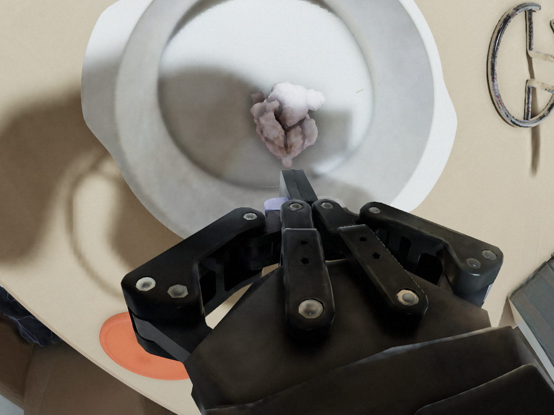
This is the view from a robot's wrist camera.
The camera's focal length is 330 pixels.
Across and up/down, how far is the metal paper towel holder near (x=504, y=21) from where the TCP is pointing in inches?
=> In the wrist camera view, aligning the jaws with the metal paper towel holder near (x=504, y=21) takes a move of 8.9 in to the right and 4.6 in up.
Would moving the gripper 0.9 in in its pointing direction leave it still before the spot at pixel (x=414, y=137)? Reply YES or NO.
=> YES
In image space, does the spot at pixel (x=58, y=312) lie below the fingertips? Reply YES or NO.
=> YES.
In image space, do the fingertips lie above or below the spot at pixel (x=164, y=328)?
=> In the picture, the fingertips are above the spot at pixel (x=164, y=328).
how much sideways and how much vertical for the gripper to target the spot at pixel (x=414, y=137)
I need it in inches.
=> In the wrist camera view, aligning the jaws with the spot at pixel (x=414, y=137) takes a move of 3.7 in to the right and 0.6 in up.
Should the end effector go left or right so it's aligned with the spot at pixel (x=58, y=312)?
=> Aligning the TCP with the spot at pixel (x=58, y=312) requires a shift to the left.
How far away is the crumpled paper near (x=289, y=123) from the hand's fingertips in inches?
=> Distance from the claw tips to the crumpled paper near (x=289, y=123) is estimated at 3.3 in.
